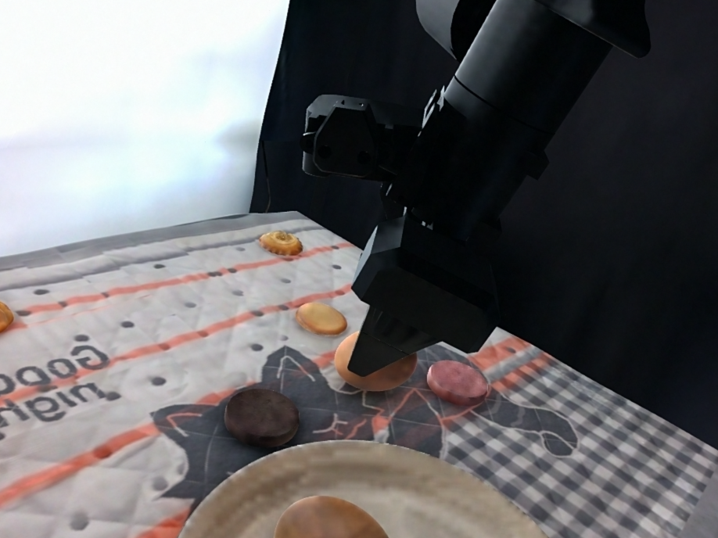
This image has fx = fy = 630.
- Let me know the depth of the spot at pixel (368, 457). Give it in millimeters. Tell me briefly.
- Somewhere near 354 mm.
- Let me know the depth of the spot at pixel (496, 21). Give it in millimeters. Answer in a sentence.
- Its depth is about 278 mm.
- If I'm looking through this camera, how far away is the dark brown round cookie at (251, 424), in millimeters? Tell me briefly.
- About 370 mm.
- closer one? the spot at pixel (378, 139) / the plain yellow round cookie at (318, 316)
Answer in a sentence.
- The spot at pixel (378, 139) is closer.
